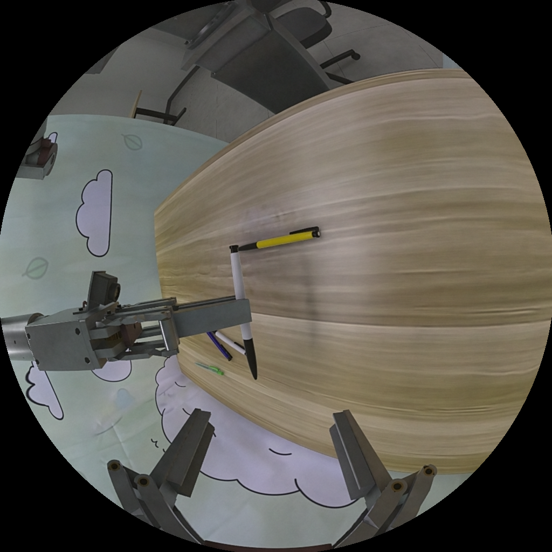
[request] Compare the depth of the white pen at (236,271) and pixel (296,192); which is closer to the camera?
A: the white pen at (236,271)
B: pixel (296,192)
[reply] A: the white pen at (236,271)
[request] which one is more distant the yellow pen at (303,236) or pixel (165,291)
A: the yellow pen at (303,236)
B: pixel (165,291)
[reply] B: pixel (165,291)
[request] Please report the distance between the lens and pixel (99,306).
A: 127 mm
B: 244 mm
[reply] A: 127 mm
